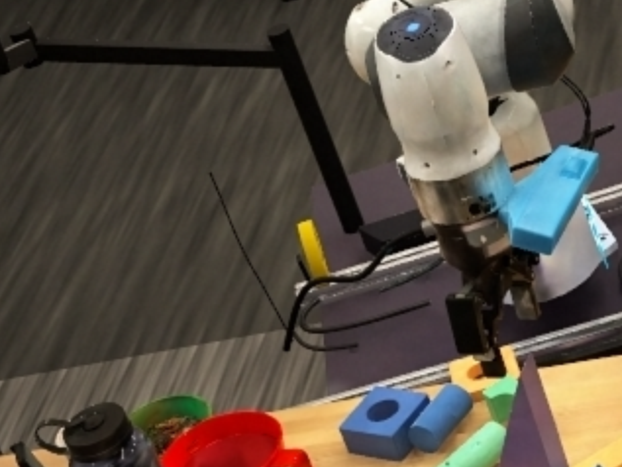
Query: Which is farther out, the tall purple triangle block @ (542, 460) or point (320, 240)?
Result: point (320, 240)
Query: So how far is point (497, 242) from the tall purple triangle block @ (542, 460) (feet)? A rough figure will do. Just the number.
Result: 1
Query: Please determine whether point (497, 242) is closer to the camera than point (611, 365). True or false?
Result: True
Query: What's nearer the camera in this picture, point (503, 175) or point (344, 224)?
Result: point (503, 175)
